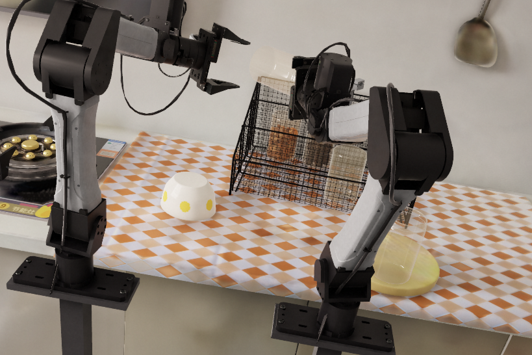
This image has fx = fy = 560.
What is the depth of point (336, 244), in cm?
88.5
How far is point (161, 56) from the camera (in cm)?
102.2
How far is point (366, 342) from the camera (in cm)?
93.5
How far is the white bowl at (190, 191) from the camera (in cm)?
124.7
